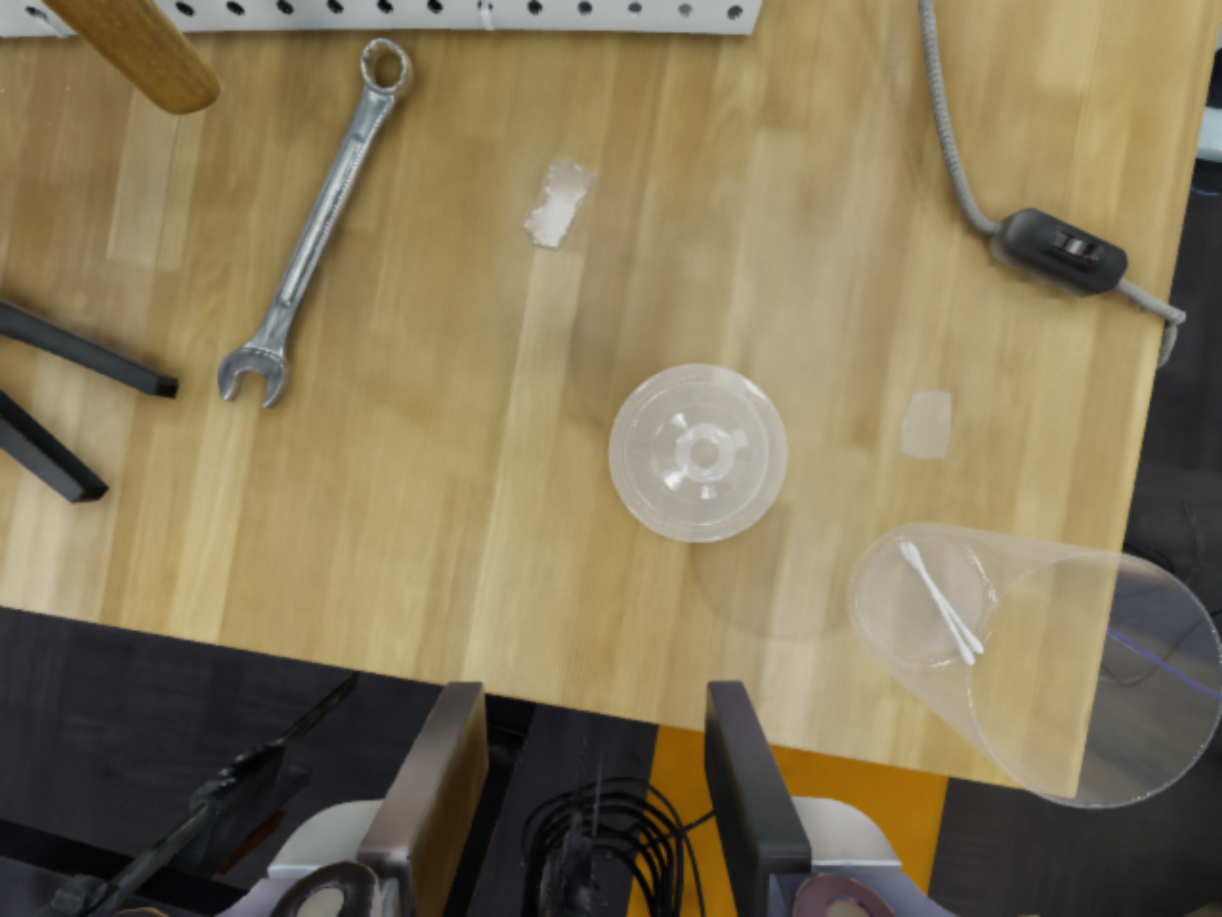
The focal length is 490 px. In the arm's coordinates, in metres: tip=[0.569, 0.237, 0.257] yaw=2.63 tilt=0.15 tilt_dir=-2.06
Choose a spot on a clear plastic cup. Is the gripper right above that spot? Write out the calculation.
Clear plastic cup: pixel (1127, 675)
Where the gripper would land: (606, 558)
Gap right in the picture: about 0.209 m
Gap up in the picture: about -0.031 m
Picture right, in the arm's axes = (cos(yaw), sin(yaw)) = (cos(2.63), sin(2.63)) = (-0.872, 0.490)
Picture up, in the arm's axes = (-sin(yaw), cos(yaw)) = (-0.490, -0.872)
Move = gap right * picture right + gap up * picture up = 0.209 * (-0.872, 0.490) + (-0.031) * (-0.490, -0.872) = (-0.167, 0.129) m
New position = tip + move = (0.569, 0.237) + (-0.167, 0.129) = (0.402, 0.366) m
Distance to move = sqrt((-0.167)^2 + 0.129^2) = 0.211 m
Lined up (within 0.02 m)? 0.211 >= 0.02, so no
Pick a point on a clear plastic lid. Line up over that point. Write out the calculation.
Clear plastic lid: pixel (684, 419)
Where the gripper would land: (606, 558)
Gap right in the picture: about 0.039 m
Gap up in the picture: about 0.075 m
Picture right, in the arm's axes = (cos(yaw), sin(yaw)) = (cos(2.63), sin(2.63)) = (-0.872, 0.490)
Picture up, in the arm's axes = (-sin(yaw), cos(yaw)) = (-0.490, -0.872)
Move = gap right * picture right + gap up * picture up = 0.039 * (-0.872, 0.490) + 0.075 * (-0.490, -0.872) = (-0.071, -0.046) m
New position = tip + move = (0.569, 0.237) + (-0.071, -0.046) = (0.498, 0.191) m
Distance to move = sqrt((-0.071)^2 + (-0.046)^2) = 0.085 m
Lined up to begin with (within 0.02 m)? 0.085 >= 0.02, so no
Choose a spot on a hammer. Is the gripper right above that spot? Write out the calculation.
Hammer: pixel (163, 79)
Where the gripper would land: (606, 558)
Gap right in the picture: about -0.175 m
Gap up in the picture: about 0.205 m
Picture right, in the arm's axes = (cos(yaw), sin(yaw)) = (cos(2.63), sin(2.63)) = (-0.872, 0.490)
Picture up, in the arm's axes = (-sin(yaw), cos(yaw)) = (-0.490, -0.872)
Move = gap right * picture right + gap up * picture up = -0.175 * (-0.872, 0.490) + 0.205 * (-0.490, -0.872) = (0.052, -0.265) m
New position = tip + move = (0.569, 0.237) + (0.052, -0.265) = (0.621, -0.028) m
Distance to move = sqrt(0.052^2 + (-0.265)^2) = 0.270 m
Lined up (within 0.02 m)? 0.270 >= 0.02, so no
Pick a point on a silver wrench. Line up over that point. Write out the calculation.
Silver wrench: pixel (277, 319)
Where the gripper would land: (606, 558)
Gap right in the picture: about -0.174 m
Gap up in the picture: about 0.127 m
Picture right, in the arm's axes = (cos(yaw), sin(yaw)) = (cos(2.63), sin(2.63)) = (-0.872, 0.490)
Picture up, in the arm's axes = (-sin(yaw), cos(yaw)) = (-0.490, -0.872)
Move = gap right * picture right + gap up * picture up = -0.174 * (-0.872, 0.490) + 0.127 * (-0.490, -0.872) = (0.089, -0.196) m
New position = tip + move = (0.569, 0.237) + (0.089, -0.196) = (0.658, 0.041) m
Distance to move = sqrt(0.089^2 + (-0.196)^2) = 0.215 m
Lined up to begin with (within 0.02 m)? 0.215 >= 0.02, so no
